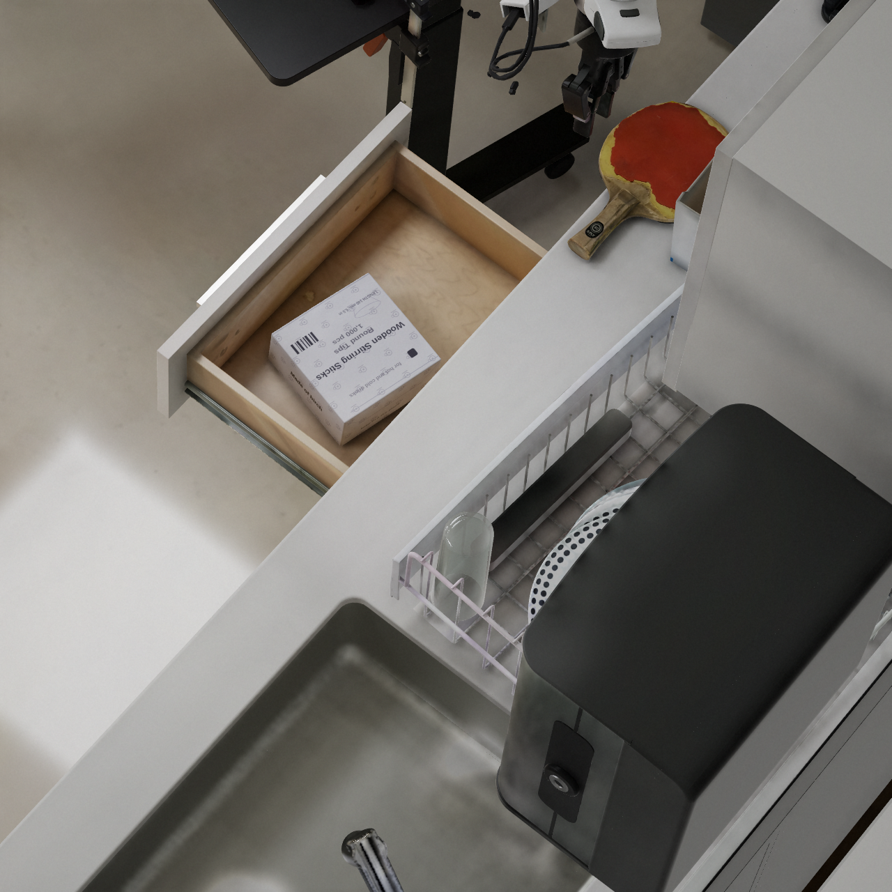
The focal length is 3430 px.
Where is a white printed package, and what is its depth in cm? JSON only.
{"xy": [338, 355], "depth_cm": 409.8}
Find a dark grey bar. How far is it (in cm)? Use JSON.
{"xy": [513, 526], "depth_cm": 386.3}
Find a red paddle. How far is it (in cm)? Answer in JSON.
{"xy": [640, 162], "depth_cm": 411.1}
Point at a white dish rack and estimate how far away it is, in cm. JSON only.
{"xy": [603, 377], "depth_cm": 387.6}
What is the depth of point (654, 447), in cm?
395.1
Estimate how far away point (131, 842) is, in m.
3.76
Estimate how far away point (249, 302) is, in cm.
409.3
